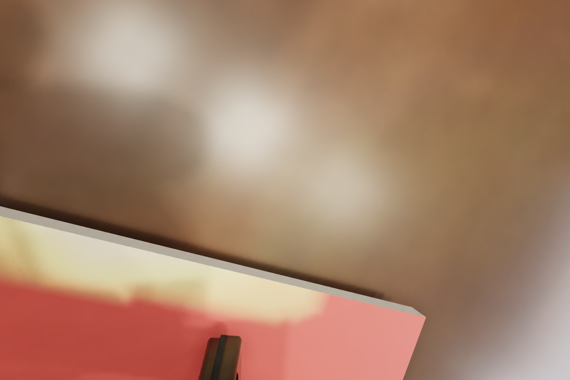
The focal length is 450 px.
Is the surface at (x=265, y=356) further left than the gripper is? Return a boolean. False
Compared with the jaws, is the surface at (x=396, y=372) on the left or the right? Right.
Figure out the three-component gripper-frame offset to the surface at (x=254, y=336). Travel 0.4 in to the right, 0.2 in up and 0.4 in forward.
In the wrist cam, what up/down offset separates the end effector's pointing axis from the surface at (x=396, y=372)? A correction of 0.8 in down.
